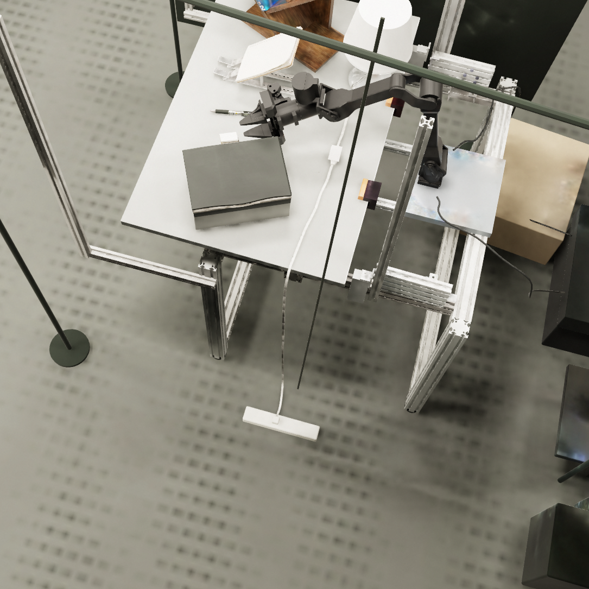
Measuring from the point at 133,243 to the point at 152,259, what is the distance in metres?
0.098

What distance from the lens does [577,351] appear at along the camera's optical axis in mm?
2998

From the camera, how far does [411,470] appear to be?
282.2 centimetres

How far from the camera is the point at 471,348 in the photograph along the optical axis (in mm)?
3012

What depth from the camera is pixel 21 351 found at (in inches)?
115.24

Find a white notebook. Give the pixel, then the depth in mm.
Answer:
[273,58], 2247 mm

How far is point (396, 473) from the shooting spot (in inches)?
110.90

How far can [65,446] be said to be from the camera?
2.799m

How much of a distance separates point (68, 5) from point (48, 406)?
1.786 m

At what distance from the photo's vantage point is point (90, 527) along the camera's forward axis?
8.850 feet

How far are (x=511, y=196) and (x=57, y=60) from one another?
1921 millimetres

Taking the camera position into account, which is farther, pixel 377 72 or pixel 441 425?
pixel 441 425

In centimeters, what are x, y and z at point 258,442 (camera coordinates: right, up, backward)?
(-12.2, -50.0, -283.7)

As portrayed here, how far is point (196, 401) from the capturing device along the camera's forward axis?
288.3cm

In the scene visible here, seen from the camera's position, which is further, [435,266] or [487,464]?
[435,266]

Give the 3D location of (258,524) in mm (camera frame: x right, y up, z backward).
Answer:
(-117, -746, -2728)

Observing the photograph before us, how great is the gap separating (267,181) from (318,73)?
480 millimetres

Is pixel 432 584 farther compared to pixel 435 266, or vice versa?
pixel 435 266
